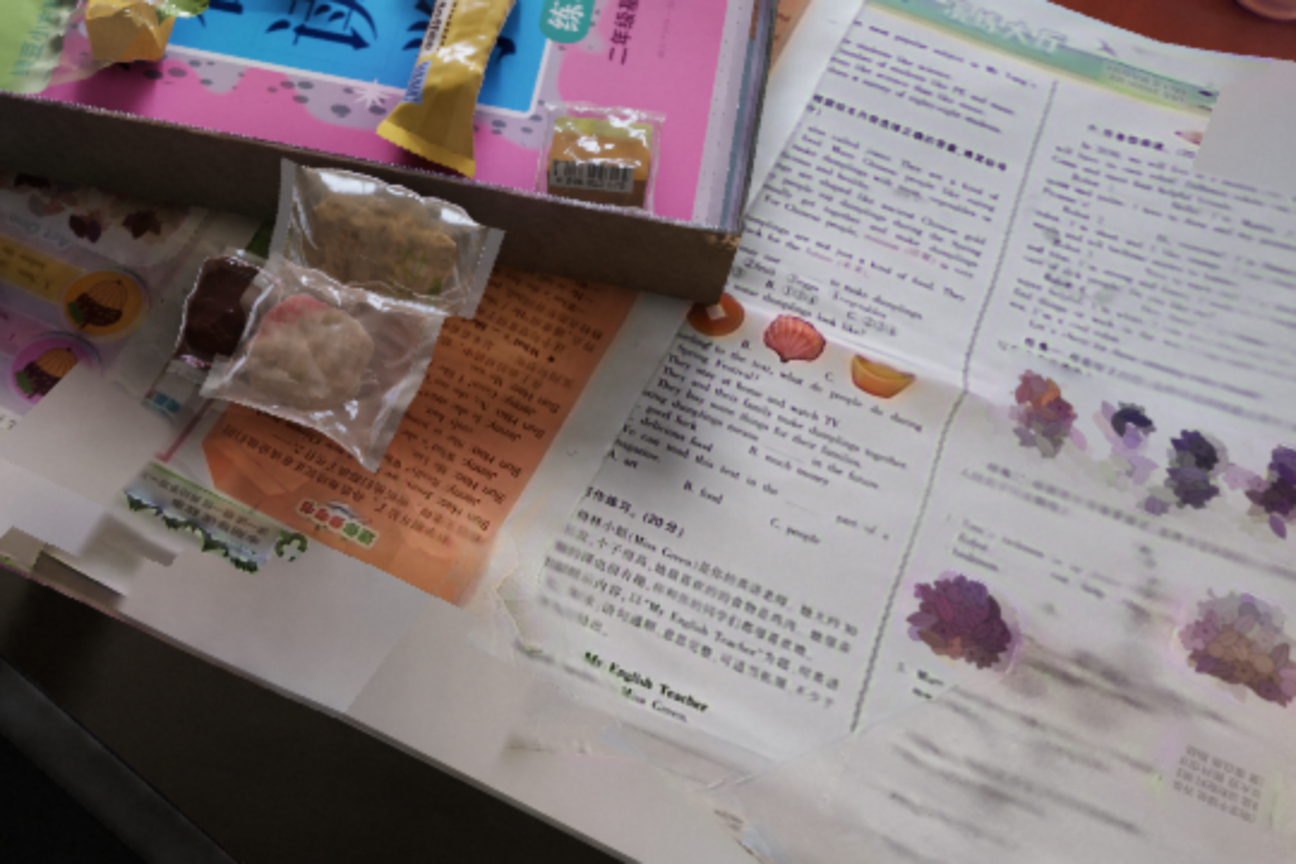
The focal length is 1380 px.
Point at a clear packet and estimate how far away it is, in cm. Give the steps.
Position in the image: (349, 349)
Endpoints: (247, 322), (413, 395)
Apparent size = sqrt((413 - 247)^2 + (395 - 322)^2) = 181 px
True size: about 5.7 cm
Depth = focal length * true size / apparent size = 1380 * 5.7 / 181 = 43.5 cm
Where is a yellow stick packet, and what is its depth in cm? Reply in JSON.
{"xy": [435, 114], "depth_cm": 47.6}
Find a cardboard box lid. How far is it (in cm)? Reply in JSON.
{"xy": [212, 154], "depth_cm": 45.3}
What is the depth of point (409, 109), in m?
0.48
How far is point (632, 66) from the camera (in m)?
0.51
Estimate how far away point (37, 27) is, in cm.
49.6
